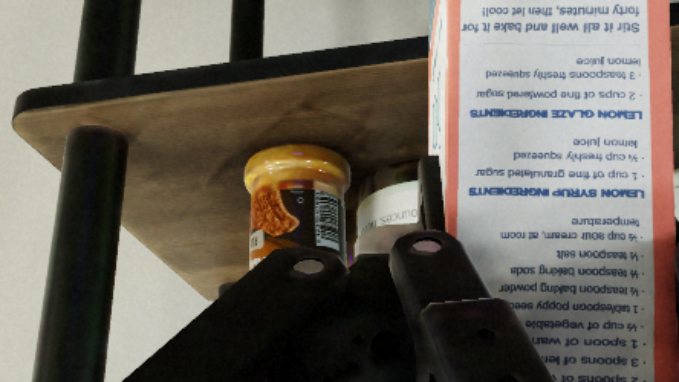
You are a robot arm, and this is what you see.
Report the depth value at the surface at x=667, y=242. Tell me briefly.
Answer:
125 millimetres from the camera.
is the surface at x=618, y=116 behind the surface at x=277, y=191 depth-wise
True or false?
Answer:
false
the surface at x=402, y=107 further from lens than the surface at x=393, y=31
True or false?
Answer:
false
